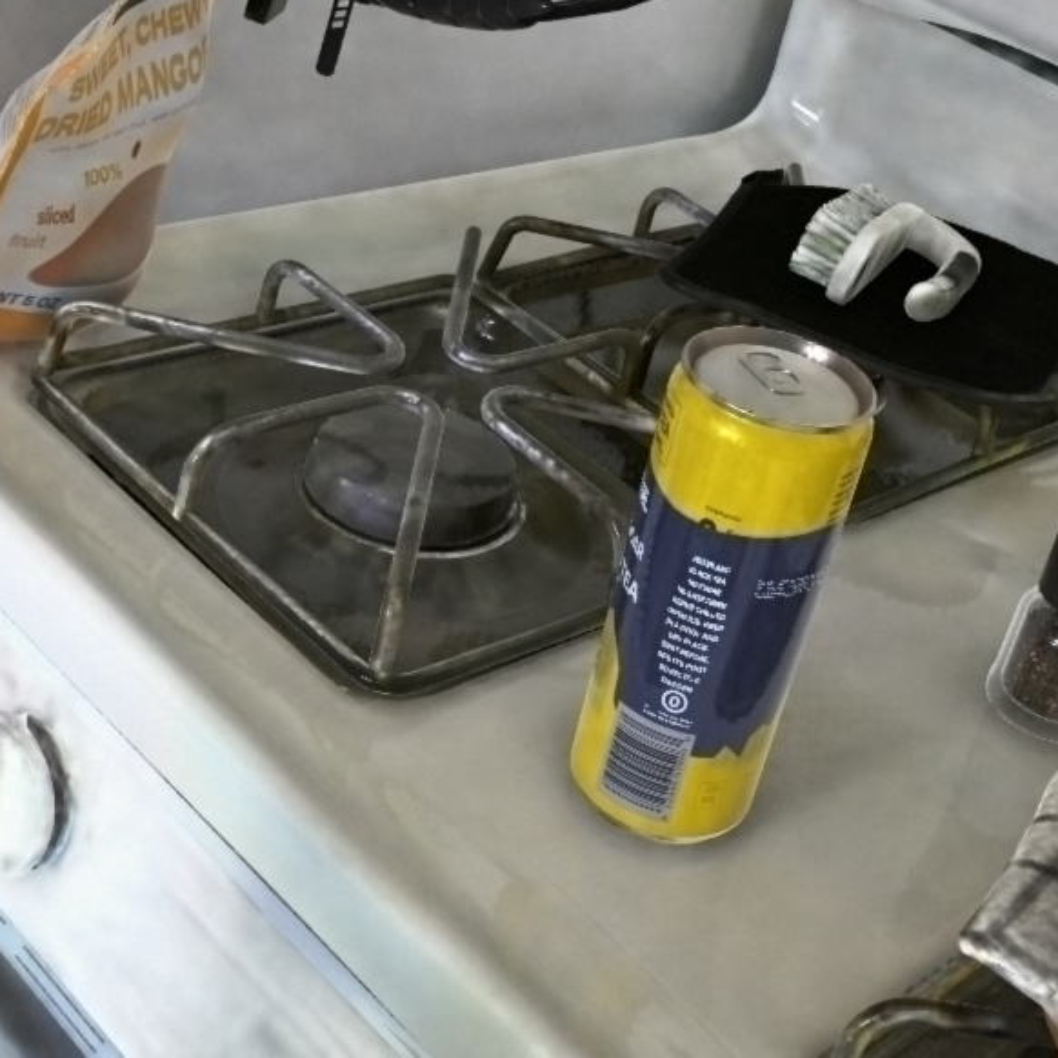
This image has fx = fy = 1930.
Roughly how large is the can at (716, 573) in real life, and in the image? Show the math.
True size ≈ 15.3 cm
Opposite edges: (630, 834), (795, 334)
Apparent size = √((795 − 630)² + (834 − 334)²) = 527 px
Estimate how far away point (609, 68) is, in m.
1.021
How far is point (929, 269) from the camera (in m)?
0.871
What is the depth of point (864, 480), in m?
0.832
